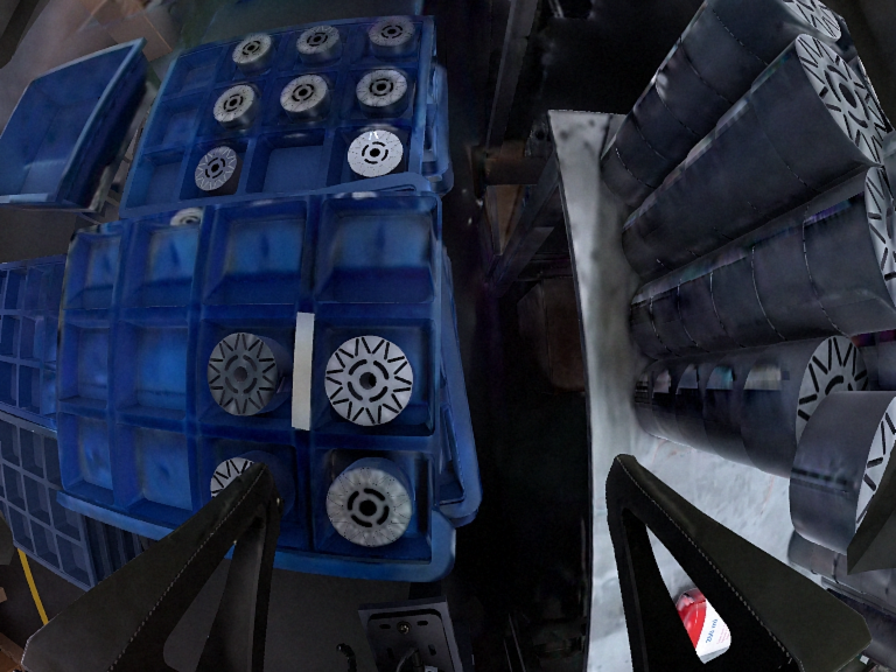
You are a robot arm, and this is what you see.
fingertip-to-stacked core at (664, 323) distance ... 9.7 inches
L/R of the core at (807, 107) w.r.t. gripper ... Right
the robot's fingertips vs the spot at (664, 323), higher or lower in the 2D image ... Lower
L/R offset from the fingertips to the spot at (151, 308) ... Left 11.8 inches
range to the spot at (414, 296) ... 14.7 inches
